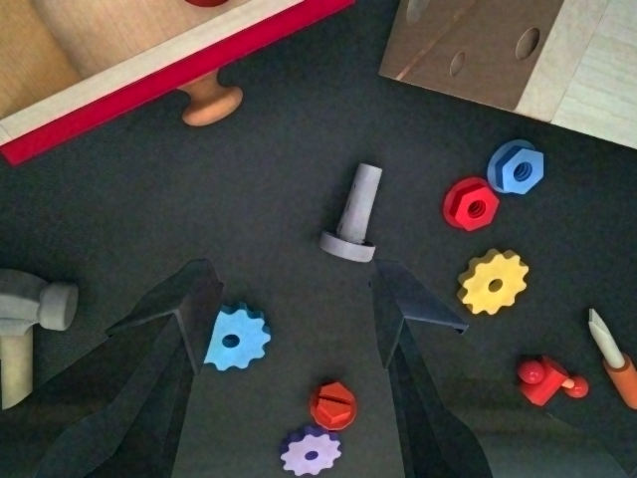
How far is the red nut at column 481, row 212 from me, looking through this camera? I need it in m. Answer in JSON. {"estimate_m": 0.271}
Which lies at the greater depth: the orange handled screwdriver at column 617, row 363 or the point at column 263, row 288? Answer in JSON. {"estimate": "orange handled screwdriver at column 617, row 363"}
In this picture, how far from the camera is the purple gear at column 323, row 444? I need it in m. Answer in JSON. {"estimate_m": 0.345}
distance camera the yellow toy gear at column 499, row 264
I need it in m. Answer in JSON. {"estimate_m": 0.296}
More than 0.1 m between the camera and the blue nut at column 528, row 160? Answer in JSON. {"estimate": true}
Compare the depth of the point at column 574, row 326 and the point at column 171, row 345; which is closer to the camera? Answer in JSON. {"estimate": "point at column 171, row 345"}
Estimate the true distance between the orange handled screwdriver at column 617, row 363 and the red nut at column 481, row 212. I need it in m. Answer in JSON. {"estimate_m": 0.221}
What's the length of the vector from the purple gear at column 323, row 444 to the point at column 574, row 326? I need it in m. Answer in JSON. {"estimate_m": 0.237}
